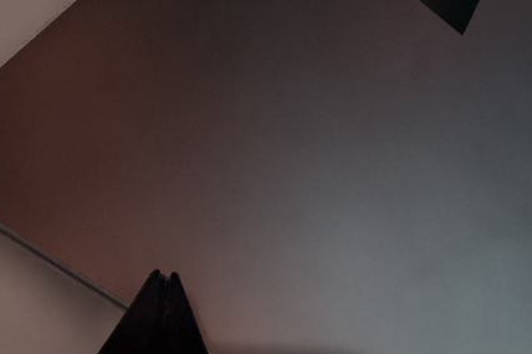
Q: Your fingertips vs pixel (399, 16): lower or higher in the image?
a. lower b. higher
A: a
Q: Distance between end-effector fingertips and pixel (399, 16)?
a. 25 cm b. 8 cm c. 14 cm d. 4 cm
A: c
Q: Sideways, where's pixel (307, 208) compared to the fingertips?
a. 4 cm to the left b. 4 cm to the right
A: b
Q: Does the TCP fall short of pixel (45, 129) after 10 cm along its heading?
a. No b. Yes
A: a
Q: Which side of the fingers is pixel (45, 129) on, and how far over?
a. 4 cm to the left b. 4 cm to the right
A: a
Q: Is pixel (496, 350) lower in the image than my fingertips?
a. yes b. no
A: a
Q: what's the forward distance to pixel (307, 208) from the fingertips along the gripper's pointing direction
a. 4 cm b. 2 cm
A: a
